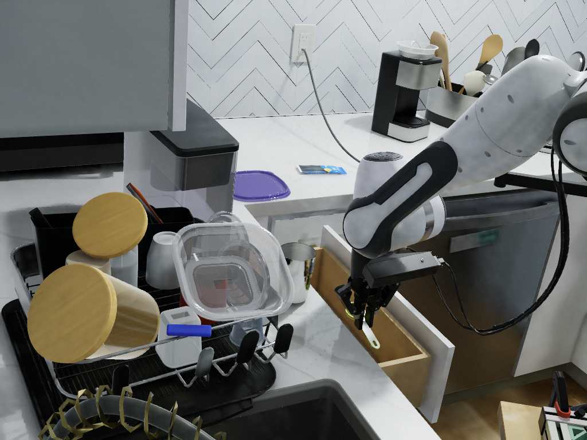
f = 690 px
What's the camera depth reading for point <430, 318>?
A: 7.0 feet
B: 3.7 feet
A: 7.0 feet
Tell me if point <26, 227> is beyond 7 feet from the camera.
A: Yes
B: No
B: No
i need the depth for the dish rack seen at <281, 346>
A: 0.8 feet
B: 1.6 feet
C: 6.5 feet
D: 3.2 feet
D: 3.2 feet
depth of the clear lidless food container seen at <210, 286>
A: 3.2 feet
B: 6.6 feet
A: 3.2 feet
